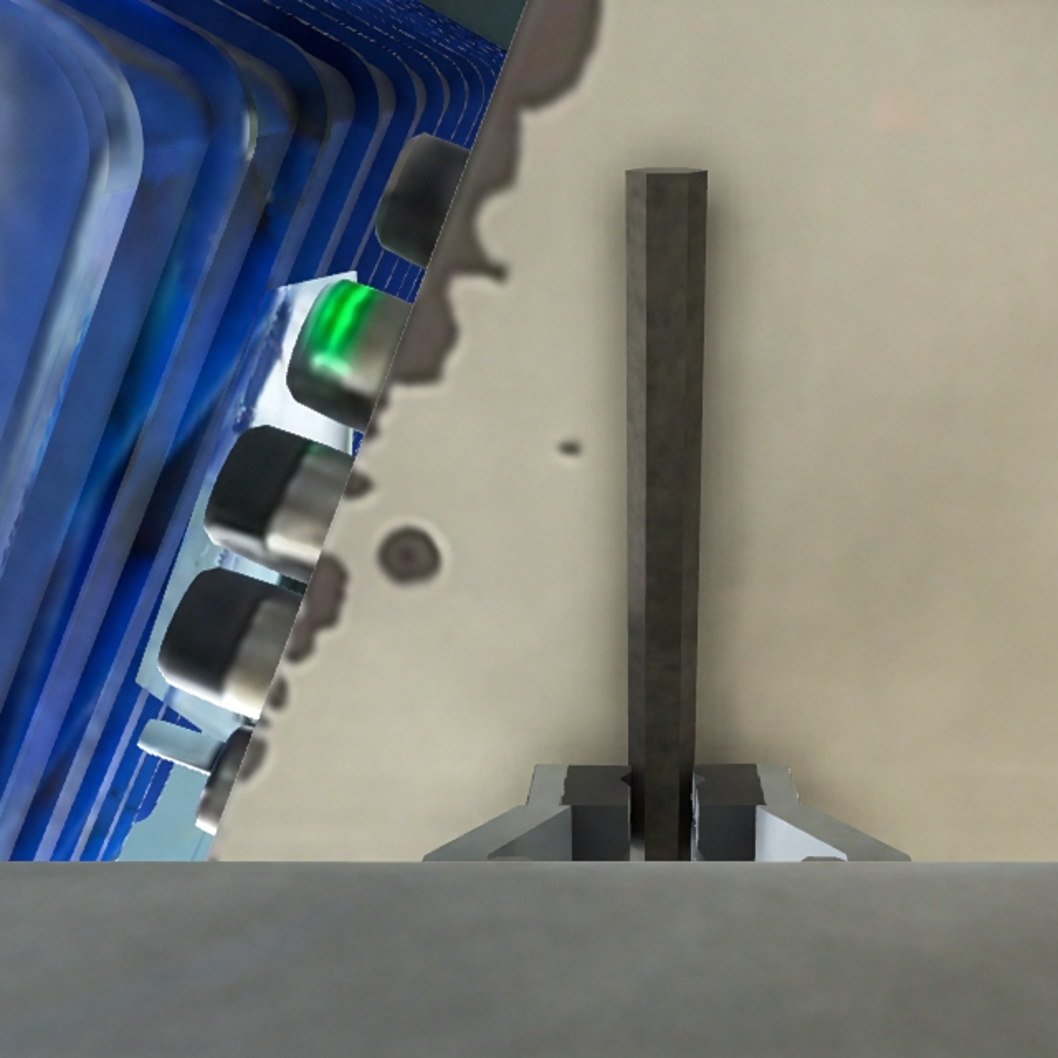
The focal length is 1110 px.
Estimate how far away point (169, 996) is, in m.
0.098
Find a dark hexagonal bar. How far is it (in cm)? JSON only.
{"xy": [658, 395], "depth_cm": 14.4}
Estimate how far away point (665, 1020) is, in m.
0.095
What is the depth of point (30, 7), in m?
0.157
